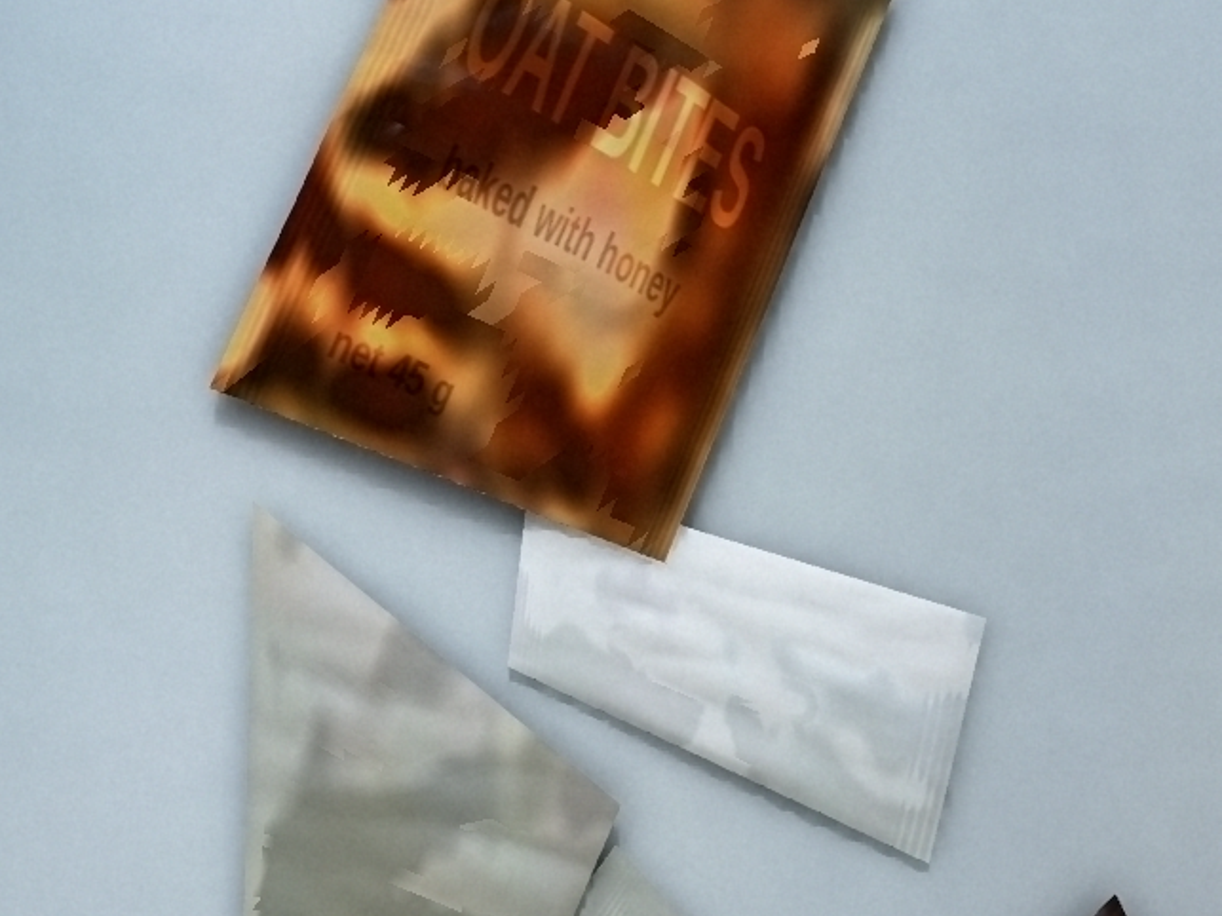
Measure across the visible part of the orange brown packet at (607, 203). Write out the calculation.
Actual size: about 13.2 cm
Edge pixels: (342, 97), (780, 273)
Size in the image = sqrt((780 - 342)^2 + (273 - 97)^2) = 472 px
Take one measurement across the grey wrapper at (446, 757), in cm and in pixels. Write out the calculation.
Actual size: about 8.6 cm
Edge pixels: (247, 753), (568, 760)
Size in the image = sqrt((568 - 247)^2 + (760 - 753)^2) = 321 px
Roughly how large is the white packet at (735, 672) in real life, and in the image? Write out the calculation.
Actual size: about 12.8 cm
Edge pixels: (515, 605), (957, 740)
Size in the image = sqrt((957 - 515)^2 + (740 - 605)^2) = 462 px
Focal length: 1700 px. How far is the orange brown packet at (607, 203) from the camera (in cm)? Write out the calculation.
Depth = focal length * actual size / size in the image = 1700 * 13.2 / 472 = 47.5 cm
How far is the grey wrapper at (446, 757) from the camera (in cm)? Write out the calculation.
Depth = focal length * actual size / size in the image = 1700 * 8.6 / 321 = 45.5 cm
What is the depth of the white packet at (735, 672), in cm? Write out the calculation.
Depth = focal length * actual size / size in the image = 1700 * 12.8 / 462 = 47.1 cm
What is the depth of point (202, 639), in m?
0.46
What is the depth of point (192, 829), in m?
0.46
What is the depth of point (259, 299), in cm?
46.8
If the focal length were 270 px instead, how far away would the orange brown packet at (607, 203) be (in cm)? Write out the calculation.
Depth = focal length * actual size / size in the image = 270 * 13.2 / 472 = 7.6 cm
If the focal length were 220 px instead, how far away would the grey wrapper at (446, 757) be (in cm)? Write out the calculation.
Depth = focal length * actual size / size in the image = 220 * 8.6 / 321 = 5.9 cm
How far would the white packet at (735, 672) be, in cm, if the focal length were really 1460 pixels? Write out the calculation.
Depth = focal length * actual size / size in the image = 1460 * 12.8 / 462 = 40.5 cm
